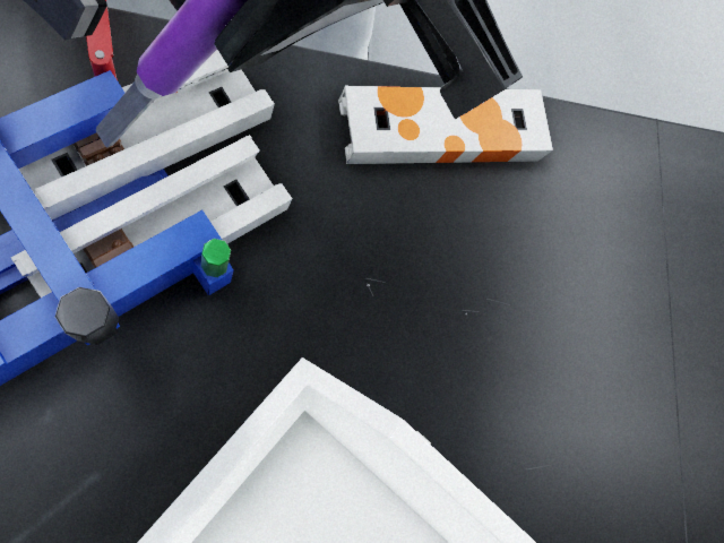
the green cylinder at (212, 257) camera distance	30.1 cm
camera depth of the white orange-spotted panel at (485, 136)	41.7 cm
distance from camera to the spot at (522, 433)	39.6 cm
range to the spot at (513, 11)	143.9 cm
